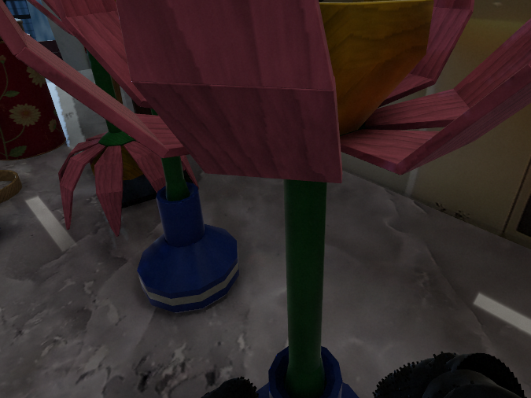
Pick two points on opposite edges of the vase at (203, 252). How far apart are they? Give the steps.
Physical size: about 7.5 cm
Edges: (155, 240), (239, 262)
Apparent size = sqrt((239 - 155)^2 + (262 - 240)^2) = 87 px
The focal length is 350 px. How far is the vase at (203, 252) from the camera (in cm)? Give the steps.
Distance = focal length * physical size / apparent size = 350 * 7.5 / 87 = 30.2 cm
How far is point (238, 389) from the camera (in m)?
0.10
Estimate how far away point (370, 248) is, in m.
0.37
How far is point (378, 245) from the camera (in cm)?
37.0
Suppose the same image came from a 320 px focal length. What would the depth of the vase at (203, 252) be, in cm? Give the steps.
Distance = focal length * physical size / apparent size = 320 * 7.5 / 87 = 27.6 cm
